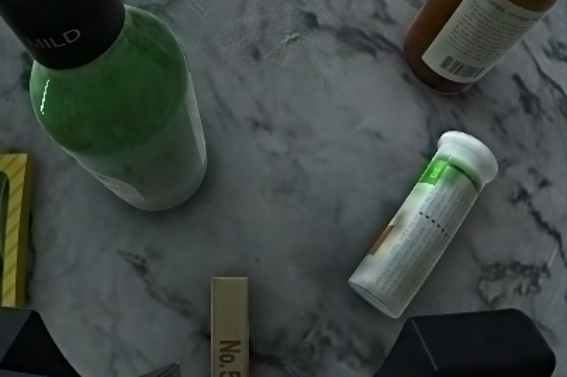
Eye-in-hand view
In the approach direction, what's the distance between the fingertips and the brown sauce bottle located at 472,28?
Approx. 7.1 centimeters.
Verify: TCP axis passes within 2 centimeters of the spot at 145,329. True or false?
False.
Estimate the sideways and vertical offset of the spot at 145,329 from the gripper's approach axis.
Left by 4.1 centimeters, down by 1.3 centimeters.
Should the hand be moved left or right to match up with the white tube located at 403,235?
Right.
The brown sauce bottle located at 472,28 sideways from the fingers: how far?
Right by 10.4 centimeters.
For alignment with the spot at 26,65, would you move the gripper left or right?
Left.
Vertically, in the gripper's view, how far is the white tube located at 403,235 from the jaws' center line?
Up by 3.6 centimeters.
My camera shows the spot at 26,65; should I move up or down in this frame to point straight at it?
Up.
